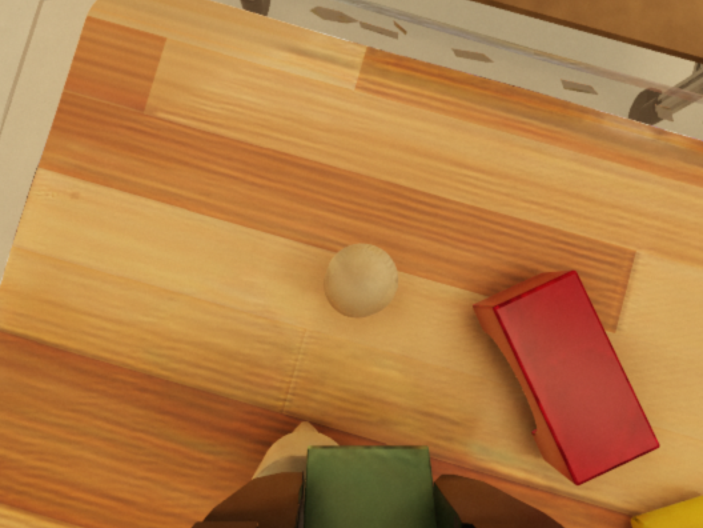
- the red arch block at (606, 438) z distance from camera (cm): 17.6
- the spot at (433, 203) distance from lens (cm): 20.9
- sensor-to-spot at (575, 492) distance (cm): 20.4
- the spot at (306, 303) depth from viewpoint (cm): 20.6
- the spot at (400, 394) depth value (cm): 20.5
- the spot at (81, 127) range from camera (cm): 20.9
- 3D dist the red arch block at (606, 438) to the spot at (306, 303) (cm): 10.7
